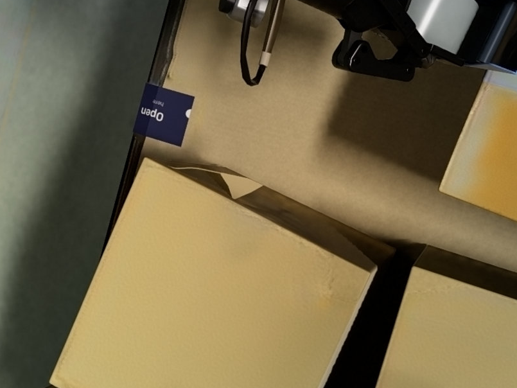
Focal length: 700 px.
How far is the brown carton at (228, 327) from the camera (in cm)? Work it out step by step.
Real size: about 27.4 cm
Endpoints: (97, 266), (335, 378)
Size in the image = sqrt((335 - 97)^2 + (378 - 266)^2) = 263 px
Depth = focal length * real size / size in the image = 700 * 27.4 / 263 = 72.9 cm
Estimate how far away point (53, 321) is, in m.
2.04
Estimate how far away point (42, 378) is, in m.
2.05
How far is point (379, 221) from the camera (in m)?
0.90
